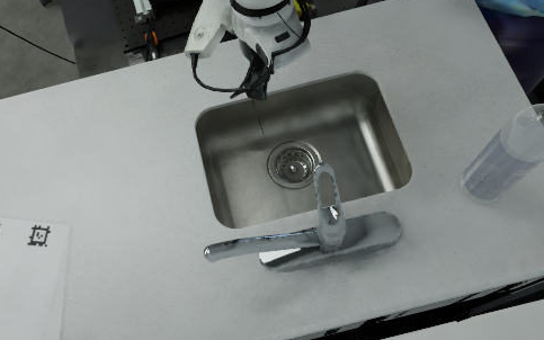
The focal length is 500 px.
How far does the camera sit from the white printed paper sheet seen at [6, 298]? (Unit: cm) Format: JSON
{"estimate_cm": 86.5}
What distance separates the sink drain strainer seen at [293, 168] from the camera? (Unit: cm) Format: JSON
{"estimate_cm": 113.0}
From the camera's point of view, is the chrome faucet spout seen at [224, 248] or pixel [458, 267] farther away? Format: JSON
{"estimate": "pixel [458, 267]"}
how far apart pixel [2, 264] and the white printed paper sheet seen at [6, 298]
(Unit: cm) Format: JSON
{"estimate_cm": 6.7}
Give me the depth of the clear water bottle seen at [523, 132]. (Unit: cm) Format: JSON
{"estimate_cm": 70.6}
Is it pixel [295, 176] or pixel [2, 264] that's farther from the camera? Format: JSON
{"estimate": "pixel [295, 176]"}
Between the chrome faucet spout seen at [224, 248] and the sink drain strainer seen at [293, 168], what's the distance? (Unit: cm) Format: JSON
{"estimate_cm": 41.5}
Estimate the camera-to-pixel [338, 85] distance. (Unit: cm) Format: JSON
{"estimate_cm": 108.9}
